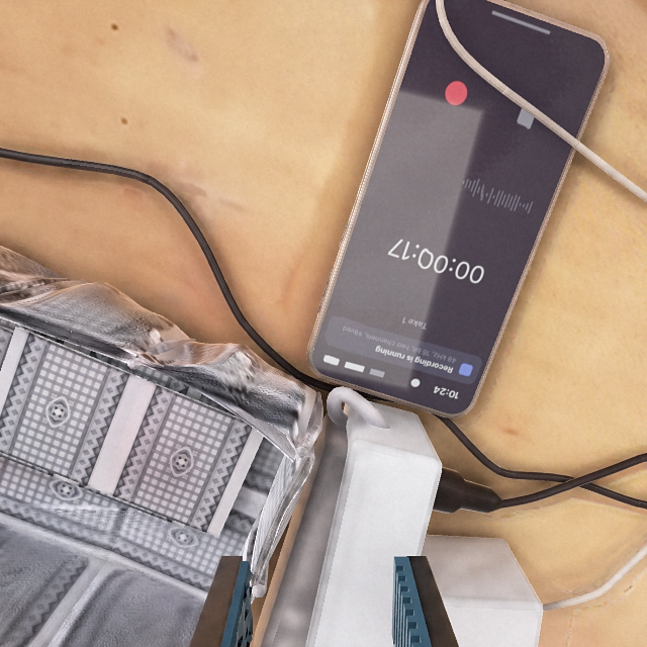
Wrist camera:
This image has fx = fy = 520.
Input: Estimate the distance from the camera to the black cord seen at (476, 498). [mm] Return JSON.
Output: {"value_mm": 235}
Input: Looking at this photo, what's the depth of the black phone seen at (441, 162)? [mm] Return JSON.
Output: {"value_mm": 212}
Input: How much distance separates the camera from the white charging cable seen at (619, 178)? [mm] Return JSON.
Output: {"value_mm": 213}
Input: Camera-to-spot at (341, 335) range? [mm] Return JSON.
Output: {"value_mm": 225}
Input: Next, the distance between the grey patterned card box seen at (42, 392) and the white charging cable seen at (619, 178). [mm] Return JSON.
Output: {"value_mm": 257}
